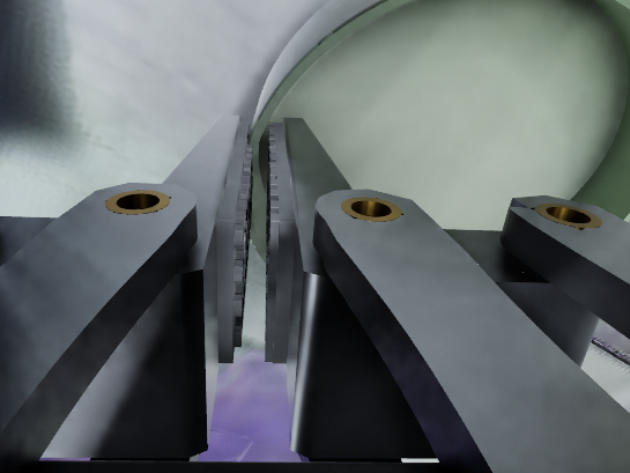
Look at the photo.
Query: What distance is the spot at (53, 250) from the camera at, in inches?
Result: About 1.3 in
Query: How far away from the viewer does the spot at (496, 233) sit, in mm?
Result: About 54 mm
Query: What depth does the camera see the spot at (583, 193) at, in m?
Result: About 0.132 m
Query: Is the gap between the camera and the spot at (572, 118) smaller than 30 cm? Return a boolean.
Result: True
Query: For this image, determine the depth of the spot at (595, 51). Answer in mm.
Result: About 106 mm
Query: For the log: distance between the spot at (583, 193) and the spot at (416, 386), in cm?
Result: About 12.6 cm
